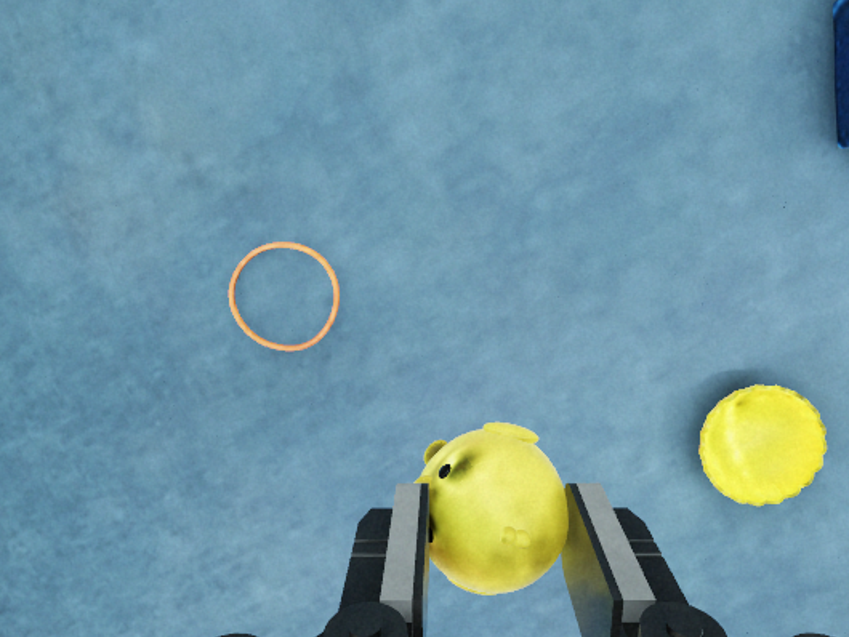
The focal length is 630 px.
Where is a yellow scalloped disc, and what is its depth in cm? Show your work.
Location: (737, 447)
Endpoints: (700, 445), (826, 445)
Apparent size = 826 - 700 = 126 px
Physical size ≈ 5.0 cm
Depth = focal length × physical size / apparent size = 630 × 5.0 / 126 = 25.0 cm
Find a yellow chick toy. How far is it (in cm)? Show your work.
Location: (479, 548)
Endpoints: (477, 430), (511, 592)
Apparent size = √((511 - 477)² + (592 - 430)²) = 166 px
Physical size ≈ 3.3 cm
Depth = focal length × physical size / apparent size = 630 × 3.3 / 166 = 12.5 cm
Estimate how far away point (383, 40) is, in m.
0.247
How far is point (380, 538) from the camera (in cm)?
11.9
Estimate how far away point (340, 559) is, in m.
0.276
